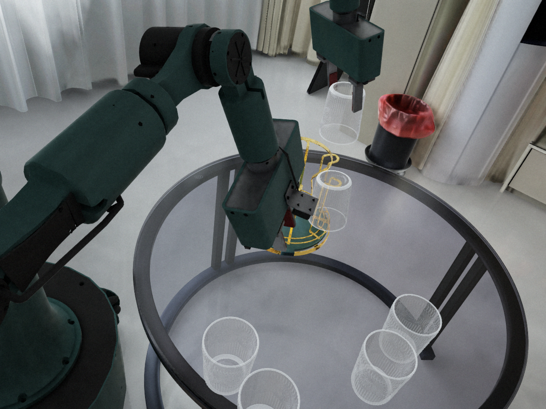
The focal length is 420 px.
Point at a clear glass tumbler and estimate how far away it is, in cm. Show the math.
Pixel: (236, 349)
Edge pixels: (230, 316), (230, 394)
Span in pixels = 394 − 316 = 78 px
Real span ≈ 11.3 cm
Distance from the camera = focal length × real span ÷ span in pixels = 420 × 11.3 ÷ 78 = 60.8 cm
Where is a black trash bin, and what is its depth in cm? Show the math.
Pixel: (411, 117)
Edge pixels: (376, 127), (426, 137)
Span in pixels = √((426 − 376)² + (137 − 127)²) = 51 px
Real span ≈ 22.0 cm
Distance from the camera = focal length × real span ÷ span in pixels = 420 × 22.0 ÷ 51 = 181.2 cm
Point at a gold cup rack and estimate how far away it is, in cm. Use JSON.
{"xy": [318, 143], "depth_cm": 77.8}
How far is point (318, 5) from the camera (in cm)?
71.3
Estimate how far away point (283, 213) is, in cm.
52.1
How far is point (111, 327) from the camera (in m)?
0.863
